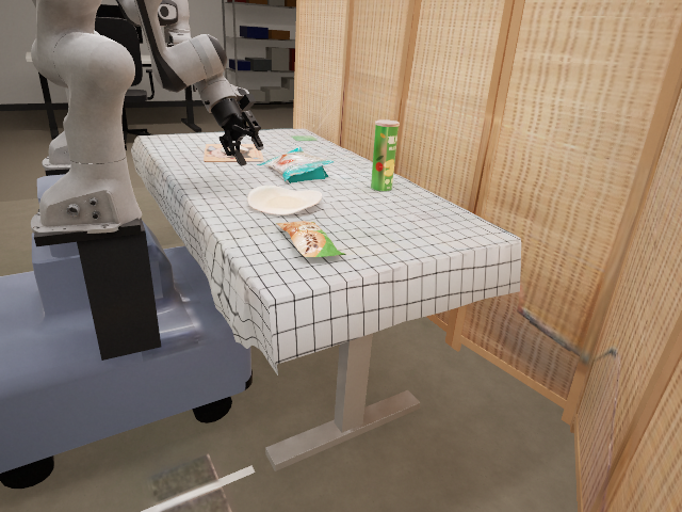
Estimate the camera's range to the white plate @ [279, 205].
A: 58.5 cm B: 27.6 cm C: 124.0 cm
C
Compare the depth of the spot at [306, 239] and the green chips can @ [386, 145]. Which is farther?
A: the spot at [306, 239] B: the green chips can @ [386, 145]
B
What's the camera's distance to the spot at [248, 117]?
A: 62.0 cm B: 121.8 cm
B
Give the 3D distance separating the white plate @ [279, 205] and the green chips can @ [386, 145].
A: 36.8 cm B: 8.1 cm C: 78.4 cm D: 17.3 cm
A
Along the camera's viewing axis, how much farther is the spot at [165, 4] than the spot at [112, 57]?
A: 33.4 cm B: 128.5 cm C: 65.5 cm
C
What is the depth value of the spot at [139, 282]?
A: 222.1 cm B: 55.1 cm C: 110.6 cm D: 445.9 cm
C
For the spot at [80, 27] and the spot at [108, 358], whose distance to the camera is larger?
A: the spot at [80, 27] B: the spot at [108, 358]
B
